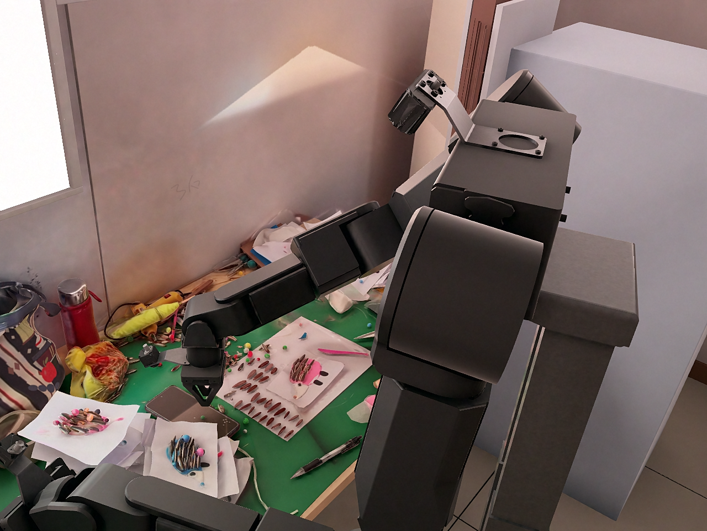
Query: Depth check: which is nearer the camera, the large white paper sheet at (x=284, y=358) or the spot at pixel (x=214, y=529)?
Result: Of the two, the large white paper sheet at (x=284, y=358) and the spot at pixel (x=214, y=529), the one nearest the camera is the spot at pixel (x=214, y=529).
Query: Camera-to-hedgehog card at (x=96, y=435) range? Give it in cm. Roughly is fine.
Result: The hedgehog card at (x=96, y=435) has a depth from the camera of 102 centimeters.
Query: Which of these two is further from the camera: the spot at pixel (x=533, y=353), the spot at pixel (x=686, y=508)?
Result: In this photo, of the spot at pixel (x=533, y=353) and the spot at pixel (x=686, y=508), the more distant one is the spot at pixel (x=686, y=508).
